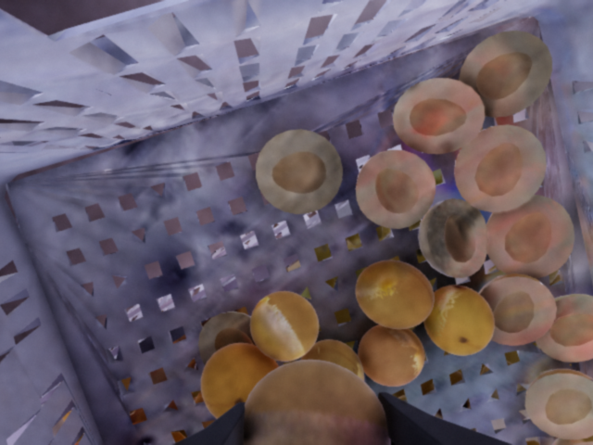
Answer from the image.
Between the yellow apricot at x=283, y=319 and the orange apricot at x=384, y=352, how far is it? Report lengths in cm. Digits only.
6.7

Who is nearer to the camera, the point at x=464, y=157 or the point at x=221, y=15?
point at x=221, y=15

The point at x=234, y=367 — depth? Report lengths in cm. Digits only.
25.8

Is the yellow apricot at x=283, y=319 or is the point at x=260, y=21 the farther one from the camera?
yellow apricot at x=283, y=319

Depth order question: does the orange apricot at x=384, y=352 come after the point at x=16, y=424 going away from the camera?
yep

